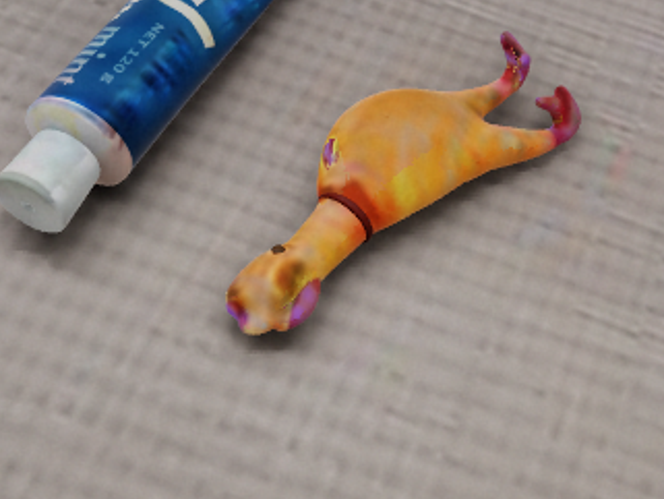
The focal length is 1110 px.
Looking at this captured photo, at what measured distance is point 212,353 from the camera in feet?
1.20

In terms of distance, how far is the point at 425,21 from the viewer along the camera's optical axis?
454 mm

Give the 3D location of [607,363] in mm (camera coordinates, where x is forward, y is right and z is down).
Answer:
(371, 94, 39)

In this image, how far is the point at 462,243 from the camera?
1.295ft

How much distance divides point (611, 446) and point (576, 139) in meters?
0.13

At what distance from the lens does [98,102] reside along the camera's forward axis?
37.1 cm

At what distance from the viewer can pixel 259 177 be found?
15.92 inches

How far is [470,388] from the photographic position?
14.28 inches

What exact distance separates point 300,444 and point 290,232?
0.08 m

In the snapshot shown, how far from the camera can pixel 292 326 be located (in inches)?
14.14

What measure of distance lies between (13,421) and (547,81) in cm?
23.6

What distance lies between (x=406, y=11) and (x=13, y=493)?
240 mm

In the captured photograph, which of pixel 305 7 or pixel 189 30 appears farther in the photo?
pixel 305 7

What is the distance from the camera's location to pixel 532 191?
41.0cm

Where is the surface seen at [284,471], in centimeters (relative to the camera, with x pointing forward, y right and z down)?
(34.3, -1.4, 6.8)

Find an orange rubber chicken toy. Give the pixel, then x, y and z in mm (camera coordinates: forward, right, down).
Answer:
[429,148], at (378, 33, -34)
